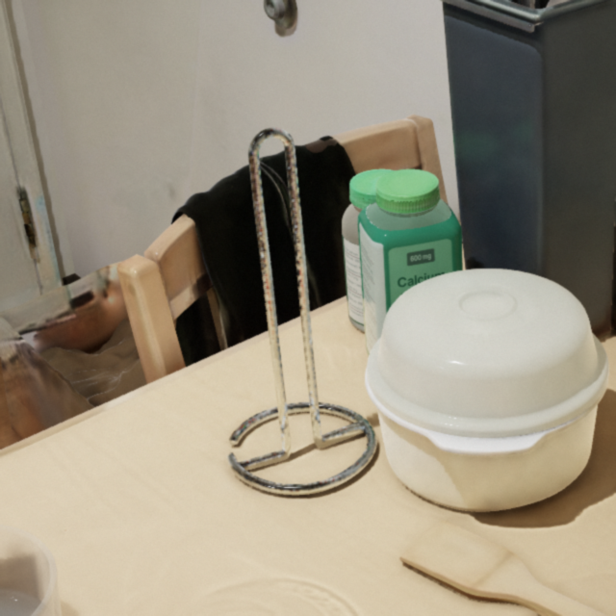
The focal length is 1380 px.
What depth does the camera see the metal paper towel holder at (316, 423) at? Give it in cm. Roughly is fine. Number only.
Answer: 123
I'd like the distance from the camera to the wooden spatula at (474, 564). Give it in cm. Roughly is fine. Number only.
Answer: 109
From where this photo was taken, how far away is the white lidded container at (526, 457)? Give it in cm. Roughly is fine. Number only.
Answer: 112
Given 300 cm, is the spot at pixel (438, 511) nearer the camera than that? True or false?
Answer: True.
How far is it from the metal paper towel holder at (316, 423) over to the wooden spatula at (474, 564)? Give it in cm. Roughly is fine. Number only.
Answer: 21
